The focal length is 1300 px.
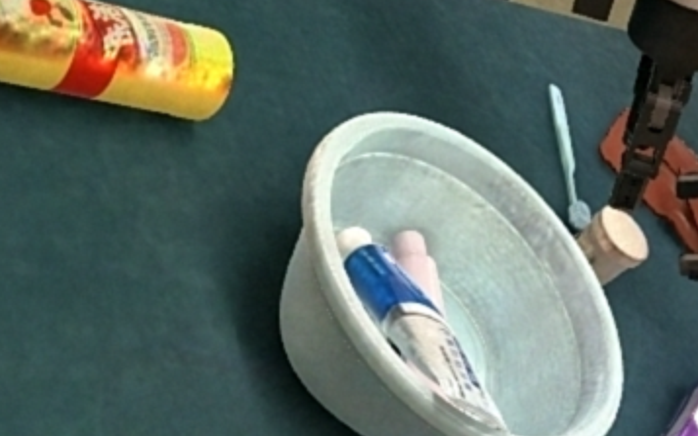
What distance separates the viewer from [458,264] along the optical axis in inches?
37.12

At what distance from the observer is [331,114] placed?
3.260 ft

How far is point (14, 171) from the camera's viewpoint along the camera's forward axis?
2.512ft

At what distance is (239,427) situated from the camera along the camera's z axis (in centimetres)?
75.6

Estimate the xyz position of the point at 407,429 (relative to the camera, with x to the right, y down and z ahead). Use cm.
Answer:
(3.5, 12.6, 77.0)

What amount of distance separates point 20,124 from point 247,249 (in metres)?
0.161

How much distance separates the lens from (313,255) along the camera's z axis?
0.745 metres

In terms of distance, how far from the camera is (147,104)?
834 mm

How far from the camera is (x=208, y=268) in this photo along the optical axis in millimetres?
816

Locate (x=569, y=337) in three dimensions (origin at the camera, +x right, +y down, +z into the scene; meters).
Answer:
(0.154, 0.083, 0.898)

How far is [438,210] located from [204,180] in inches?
6.80

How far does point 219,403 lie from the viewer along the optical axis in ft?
2.485

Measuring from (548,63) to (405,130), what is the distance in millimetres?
440

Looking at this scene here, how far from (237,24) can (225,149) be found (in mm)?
135

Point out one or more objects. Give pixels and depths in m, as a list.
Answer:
- toothbrush (575, 214): 1.113 m
